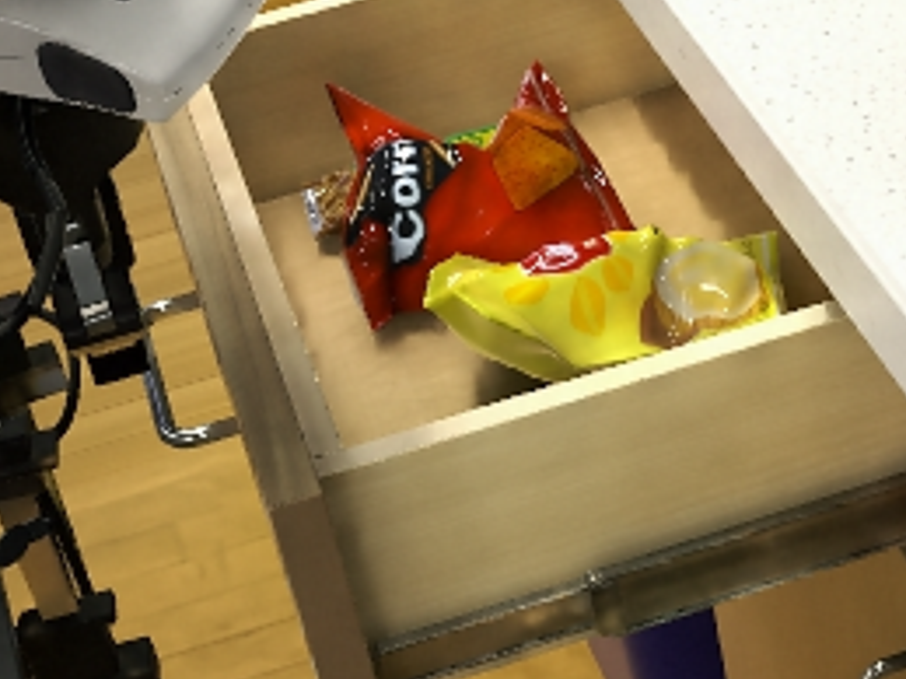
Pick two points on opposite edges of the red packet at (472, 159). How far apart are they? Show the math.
Real size ≈ 11.1 cm
Edges: (346, 209), (570, 122)
Size in pixels = √((570 − 346)² + (209 − 122)²) = 240 px
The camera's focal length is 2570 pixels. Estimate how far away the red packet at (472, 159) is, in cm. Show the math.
Distance = focal length × real size / size in pixels = 2570 × 11.1 / 240 = 118.9 cm
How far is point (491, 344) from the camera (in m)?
1.016
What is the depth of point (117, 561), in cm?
218.3
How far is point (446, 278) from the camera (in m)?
1.062
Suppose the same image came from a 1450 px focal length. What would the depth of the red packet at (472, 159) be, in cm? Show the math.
Distance = focal length × real size / size in pixels = 1450 × 11.1 / 240 = 67.1 cm
